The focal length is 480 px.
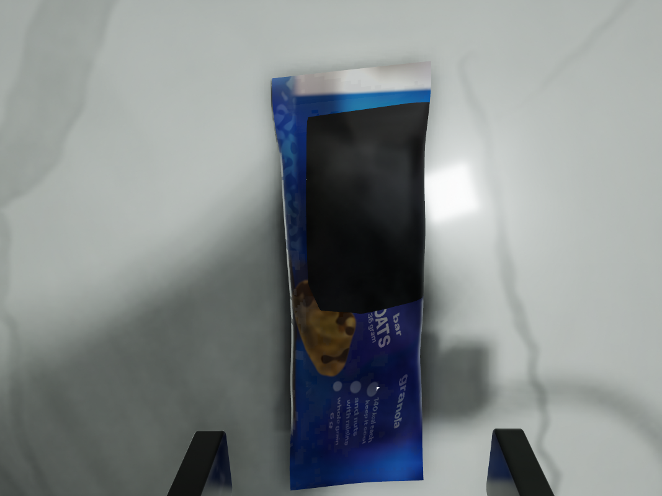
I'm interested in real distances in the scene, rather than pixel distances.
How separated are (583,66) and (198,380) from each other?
6.76 inches

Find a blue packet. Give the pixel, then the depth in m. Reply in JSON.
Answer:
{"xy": [338, 225], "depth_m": 0.151}

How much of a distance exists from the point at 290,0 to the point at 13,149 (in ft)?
0.342

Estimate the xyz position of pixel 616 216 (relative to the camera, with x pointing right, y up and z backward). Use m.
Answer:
(0.098, 0.011, -0.158)

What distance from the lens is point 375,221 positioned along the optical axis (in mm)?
150

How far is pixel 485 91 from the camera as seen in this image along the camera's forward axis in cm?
15.3

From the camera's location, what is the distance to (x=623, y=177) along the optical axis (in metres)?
0.155

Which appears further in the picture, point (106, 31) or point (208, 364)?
point (208, 364)

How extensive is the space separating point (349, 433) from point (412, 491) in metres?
0.042

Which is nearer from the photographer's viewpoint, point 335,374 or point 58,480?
point 335,374

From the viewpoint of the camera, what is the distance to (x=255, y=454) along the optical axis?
0.183m

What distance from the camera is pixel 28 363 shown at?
18.1 centimetres

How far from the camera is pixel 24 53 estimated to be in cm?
15.9

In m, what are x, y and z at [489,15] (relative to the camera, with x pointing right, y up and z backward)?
(0.050, 0.074, -0.148)

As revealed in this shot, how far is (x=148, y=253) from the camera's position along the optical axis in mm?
170

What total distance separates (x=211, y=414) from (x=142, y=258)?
0.063 metres

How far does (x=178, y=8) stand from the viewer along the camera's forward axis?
0.153m
